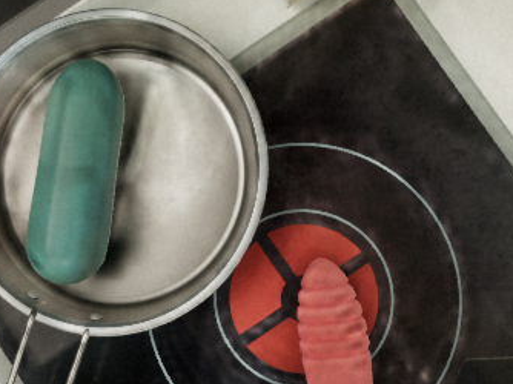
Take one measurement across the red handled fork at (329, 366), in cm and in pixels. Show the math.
True span ≈ 2.1 cm
Edges: (304, 370), (371, 361)
Span in the image = √((371 - 304)² + (370 - 361)²) = 68 px
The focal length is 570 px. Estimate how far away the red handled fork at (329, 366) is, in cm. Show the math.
Depth = focal length · true span / span in the image = 570 · 2.1 / 68 = 17.6 cm
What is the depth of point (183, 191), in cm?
19.8
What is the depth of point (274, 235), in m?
0.197
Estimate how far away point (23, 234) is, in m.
0.199
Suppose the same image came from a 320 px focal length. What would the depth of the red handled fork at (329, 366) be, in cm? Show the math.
Depth = focal length · true span / span in the image = 320 · 2.1 / 68 = 9.9 cm
